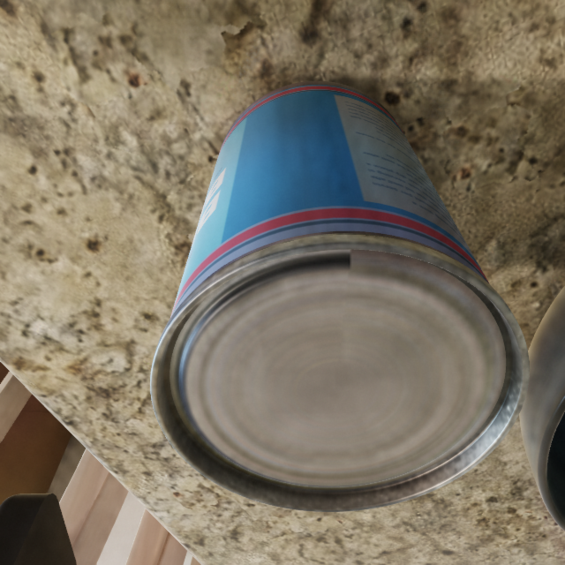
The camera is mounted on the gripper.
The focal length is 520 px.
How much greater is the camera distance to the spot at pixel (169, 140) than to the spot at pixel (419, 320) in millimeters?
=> 94 millimeters
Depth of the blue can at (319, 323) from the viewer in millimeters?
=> 98 millimeters
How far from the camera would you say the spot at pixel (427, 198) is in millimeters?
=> 114 millimeters
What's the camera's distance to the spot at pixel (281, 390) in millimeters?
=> 108 millimeters
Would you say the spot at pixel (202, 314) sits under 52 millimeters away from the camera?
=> no
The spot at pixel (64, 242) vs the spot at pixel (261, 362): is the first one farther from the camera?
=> yes
